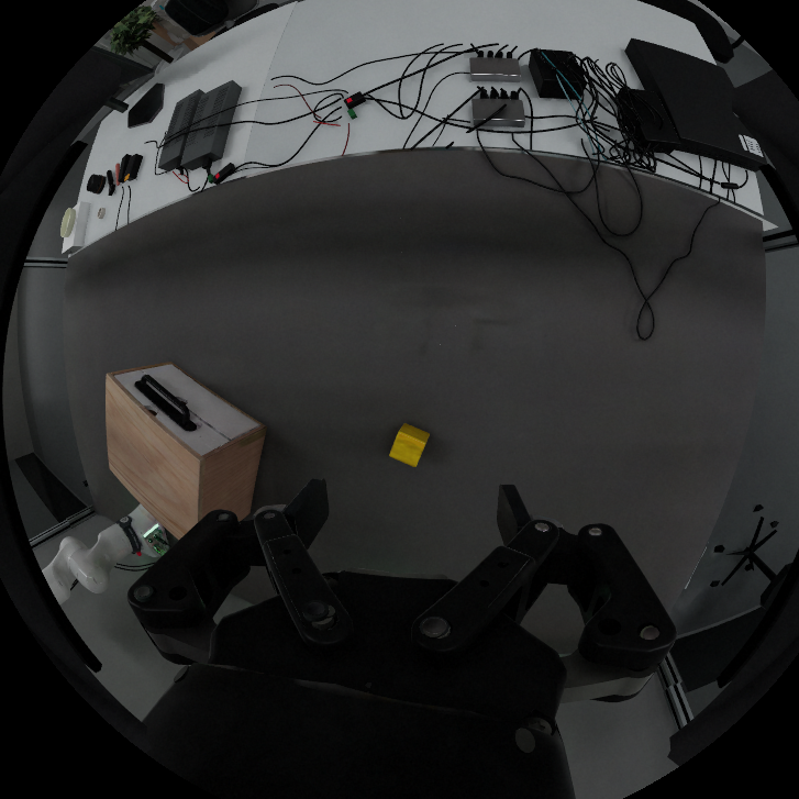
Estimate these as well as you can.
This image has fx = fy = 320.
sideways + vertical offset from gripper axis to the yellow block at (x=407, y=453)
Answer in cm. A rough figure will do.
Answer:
5 cm to the left, 11 cm down
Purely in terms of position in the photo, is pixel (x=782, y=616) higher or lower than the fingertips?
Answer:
lower
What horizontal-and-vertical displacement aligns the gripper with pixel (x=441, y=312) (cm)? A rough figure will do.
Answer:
1 cm to the right, 12 cm up
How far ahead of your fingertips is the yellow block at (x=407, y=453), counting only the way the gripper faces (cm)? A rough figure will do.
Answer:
35 cm
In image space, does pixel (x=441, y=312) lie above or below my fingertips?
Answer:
above
